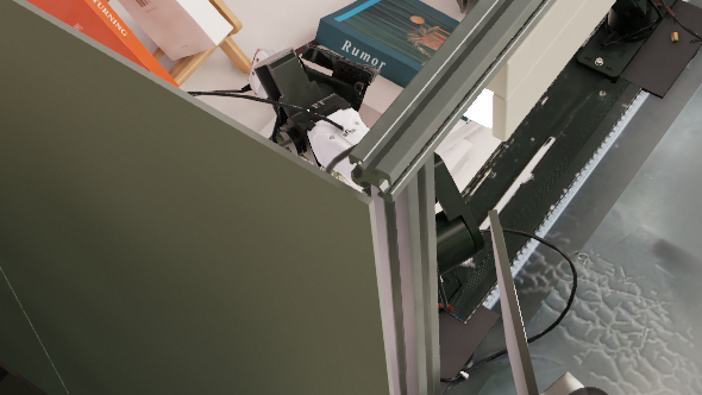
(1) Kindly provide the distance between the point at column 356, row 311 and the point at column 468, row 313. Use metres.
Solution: roughly 0.89 m
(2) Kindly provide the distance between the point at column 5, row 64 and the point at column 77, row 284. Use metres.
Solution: roughly 0.38 m
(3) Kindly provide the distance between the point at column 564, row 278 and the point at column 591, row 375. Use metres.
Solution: roughly 0.15 m
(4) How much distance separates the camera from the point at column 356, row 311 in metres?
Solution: roughly 0.98 m
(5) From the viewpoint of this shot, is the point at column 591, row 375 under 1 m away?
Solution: no
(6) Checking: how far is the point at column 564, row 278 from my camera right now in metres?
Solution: roughly 1.88 m
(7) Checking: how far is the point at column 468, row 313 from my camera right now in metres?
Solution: roughly 1.85 m
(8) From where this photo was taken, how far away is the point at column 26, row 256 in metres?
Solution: roughly 1.43 m
